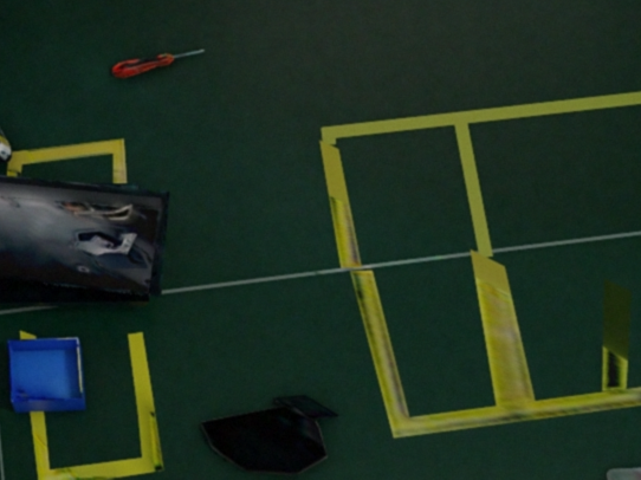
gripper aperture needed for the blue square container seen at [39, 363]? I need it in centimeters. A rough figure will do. 11 cm
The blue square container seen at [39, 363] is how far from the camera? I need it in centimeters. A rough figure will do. 434 cm
